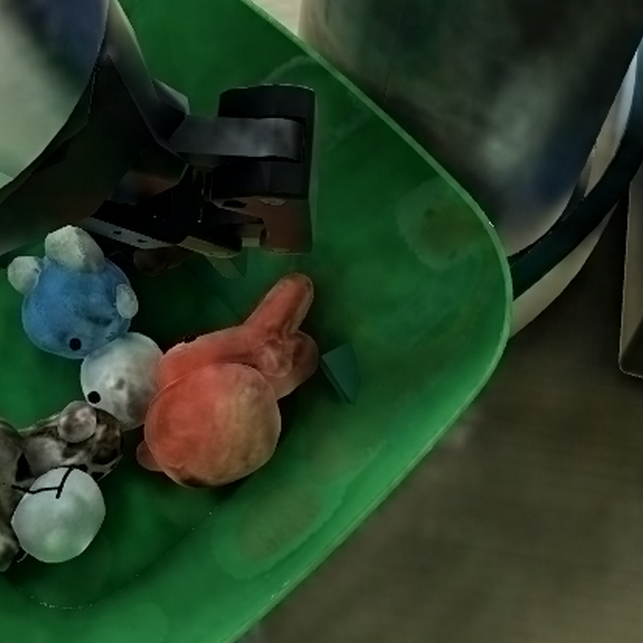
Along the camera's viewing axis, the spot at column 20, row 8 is 21.0 centimetres out.
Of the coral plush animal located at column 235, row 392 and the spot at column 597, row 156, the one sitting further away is the spot at column 597, row 156.
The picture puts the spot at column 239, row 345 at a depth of 41.4 centimetres.
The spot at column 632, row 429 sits 45.0 centimetres from the camera.
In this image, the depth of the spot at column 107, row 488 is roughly 42.3 centimetres.
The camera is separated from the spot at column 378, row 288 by 41.8 centimetres.
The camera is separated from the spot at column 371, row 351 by 42.2 centimetres.
